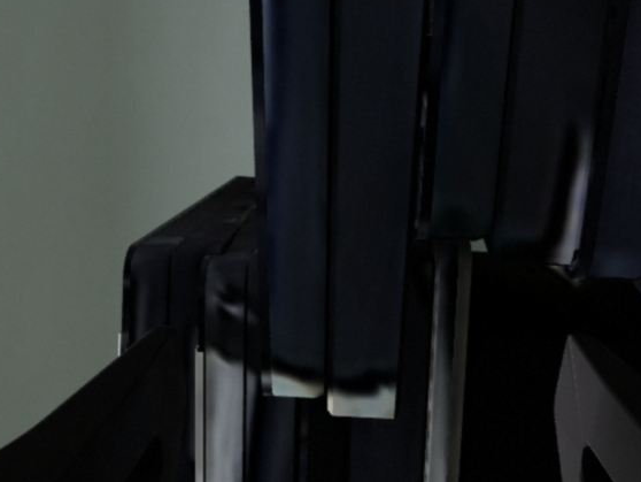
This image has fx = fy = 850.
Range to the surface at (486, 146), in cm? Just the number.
13.3
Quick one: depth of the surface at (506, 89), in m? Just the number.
0.131
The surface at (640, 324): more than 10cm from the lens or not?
yes
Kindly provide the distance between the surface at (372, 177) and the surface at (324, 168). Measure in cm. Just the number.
0.8
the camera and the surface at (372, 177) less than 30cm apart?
yes
